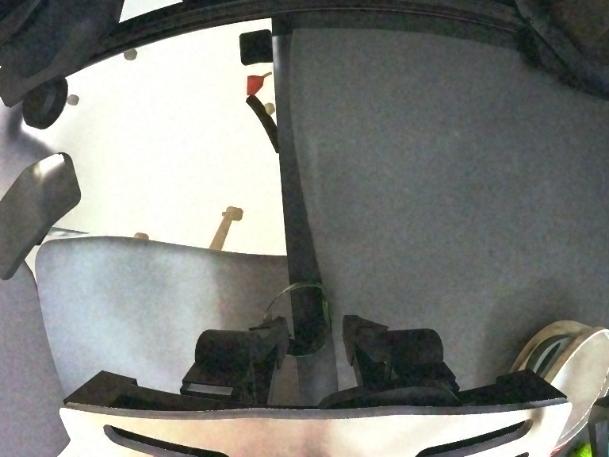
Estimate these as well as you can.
the spot at <555, 109> depth value = 17.7 centimetres.
viewer distance to the spot at <541, 297> = 18.4 centimetres.
real distance the spot at <539, 109> to the spot at <555, 109> = 2.4 centimetres.
Euclidean the spot at <541, 297>–the spot at <383, 53> = 23.3 centimetres.
the spot at <383, 53> range from camera = 17.8 centimetres.
front-most of the spot at <373, 439>, the spot at <544, 225> = The spot at <373, 439>.
the spot at <539, 109> depth (from camera) = 17.8 centimetres.
3D dist the spot at <373, 439> to the spot at <544, 225> = 22.9 centimetres.
